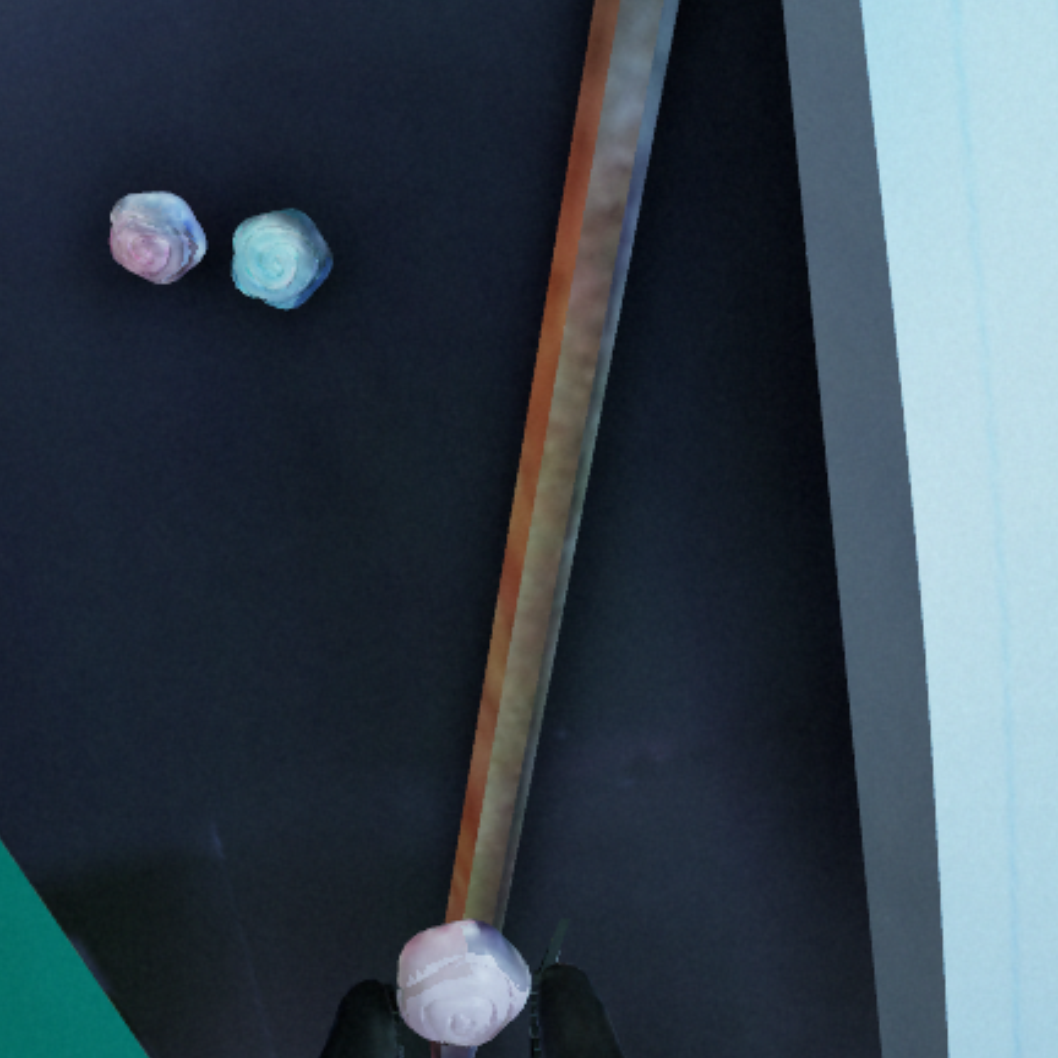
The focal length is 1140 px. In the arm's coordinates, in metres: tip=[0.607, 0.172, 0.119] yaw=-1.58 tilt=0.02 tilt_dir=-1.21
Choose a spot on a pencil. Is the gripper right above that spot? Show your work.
Pencil: pixel (591, 251)
Going straight down, the gripper lands at: (462, 624)
Error right in the picture: about 0.015 m
Error up in the picture: about 0.050 m
Picture right, in the arm's axes = (cos(yaw), sin(yaw)) = (cos(-1.58), sin(-1.58)) = (-0.009, -1.000)
Picture up, in the arm's axes = (-sin(yaw), cos(yaw)) = (1.000, -0.009)
Move = error right * picture right + error up * picture up = 0.015 * (-0.009, -1.000) + 0.050 * (1.000, -0.009) = (0.050, -0.015) m
New position = tip + move = (0.607, 0.172) + (0.050, -0.015) = (0.657, 0.157) m
Length of the move = sqrt(0.050^2 + (-0.015)^2) = 0.052 m
Lined up (within 0.02 m)? 0.052 >= 0.02, so no
